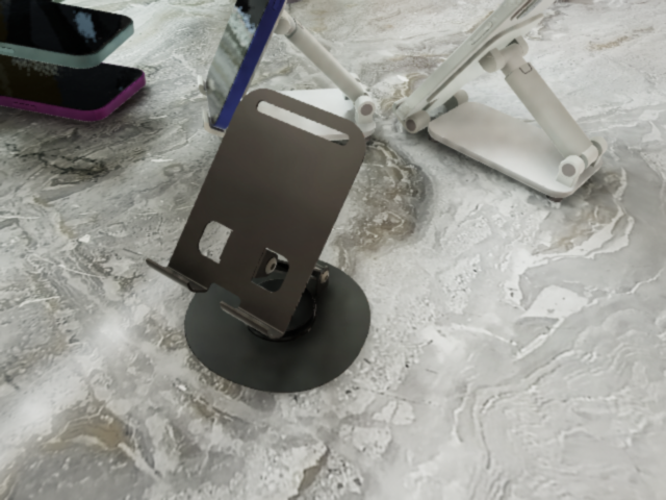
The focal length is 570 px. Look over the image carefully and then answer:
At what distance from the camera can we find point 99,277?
0.28 metres

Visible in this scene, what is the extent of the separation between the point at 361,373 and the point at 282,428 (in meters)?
0.04

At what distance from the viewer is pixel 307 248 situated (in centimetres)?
20.5

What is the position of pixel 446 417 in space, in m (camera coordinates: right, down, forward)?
(0.047, 0.069, 0.234)

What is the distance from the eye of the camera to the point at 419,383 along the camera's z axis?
245 millimetres

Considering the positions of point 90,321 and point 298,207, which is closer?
point 298,207

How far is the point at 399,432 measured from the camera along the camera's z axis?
227mm

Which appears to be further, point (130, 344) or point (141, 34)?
point (141, 34)

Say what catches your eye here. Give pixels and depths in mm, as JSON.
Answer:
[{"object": "dark phone stand", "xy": [233, 323], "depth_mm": 261}, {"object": "white phone stand", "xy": [501, 145], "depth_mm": 381}]

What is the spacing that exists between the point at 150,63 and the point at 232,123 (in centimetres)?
27.9

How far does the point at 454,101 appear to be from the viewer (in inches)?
16.71

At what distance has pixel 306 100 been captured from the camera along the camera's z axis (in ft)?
1.34

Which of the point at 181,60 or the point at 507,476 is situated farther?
the point at 181,60

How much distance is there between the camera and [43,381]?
0.23m

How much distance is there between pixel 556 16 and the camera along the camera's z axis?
0.61m

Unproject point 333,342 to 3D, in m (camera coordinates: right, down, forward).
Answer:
(0.000, 0.042, 0.257)

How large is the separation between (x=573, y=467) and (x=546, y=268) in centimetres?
11.6

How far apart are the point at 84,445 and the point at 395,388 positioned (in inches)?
4.93
